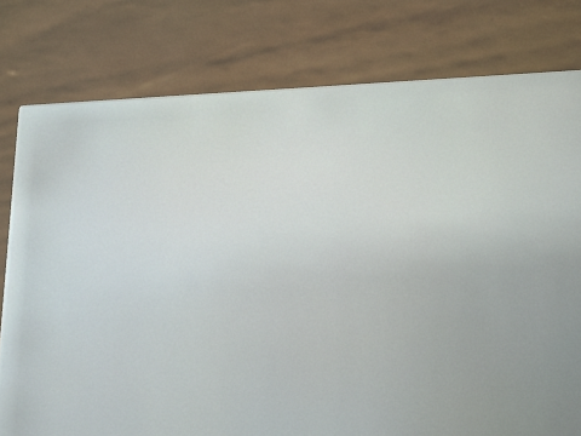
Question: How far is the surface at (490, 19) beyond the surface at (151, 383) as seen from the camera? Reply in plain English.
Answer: About 98 millimetres further away.

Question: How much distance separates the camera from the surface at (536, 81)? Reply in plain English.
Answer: Roughly 100 millimetres.

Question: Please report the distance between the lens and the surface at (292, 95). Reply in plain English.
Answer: Roughly 101 millimetres.

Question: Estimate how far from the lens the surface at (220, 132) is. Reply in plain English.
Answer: It's 99 millimetres away.

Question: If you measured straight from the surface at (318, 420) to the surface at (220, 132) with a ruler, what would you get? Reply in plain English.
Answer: ~32 millimetres

